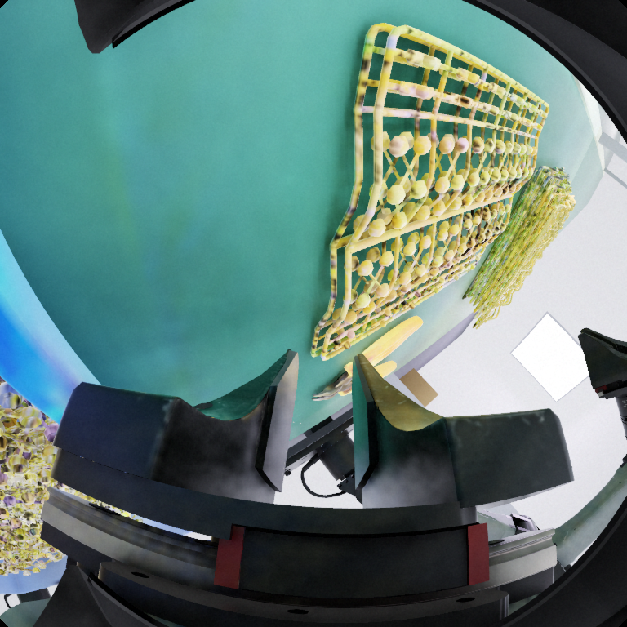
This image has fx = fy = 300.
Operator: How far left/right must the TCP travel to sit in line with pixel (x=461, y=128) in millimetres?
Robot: 75 mm to the right.
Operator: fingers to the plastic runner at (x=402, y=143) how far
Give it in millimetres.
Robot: Roughly 98 mm.
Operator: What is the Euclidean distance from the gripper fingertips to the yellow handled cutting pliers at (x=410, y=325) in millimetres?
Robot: Roughly 176 mm.
